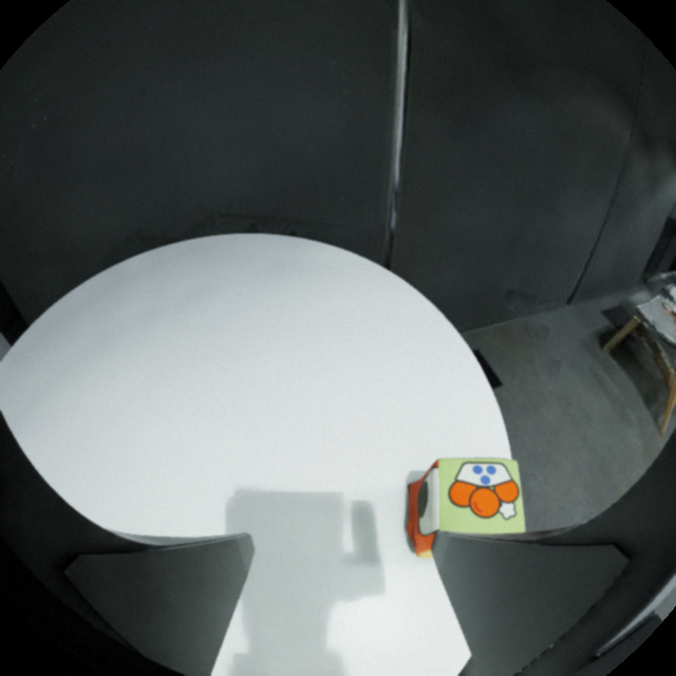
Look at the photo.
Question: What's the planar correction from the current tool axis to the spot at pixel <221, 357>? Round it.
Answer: 17cm left, 0cm up

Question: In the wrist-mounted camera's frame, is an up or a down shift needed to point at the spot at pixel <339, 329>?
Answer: up

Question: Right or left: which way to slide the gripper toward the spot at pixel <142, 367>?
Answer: left

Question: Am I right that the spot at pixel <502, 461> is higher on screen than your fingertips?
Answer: yes

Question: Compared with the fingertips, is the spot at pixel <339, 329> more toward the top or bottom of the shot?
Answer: top

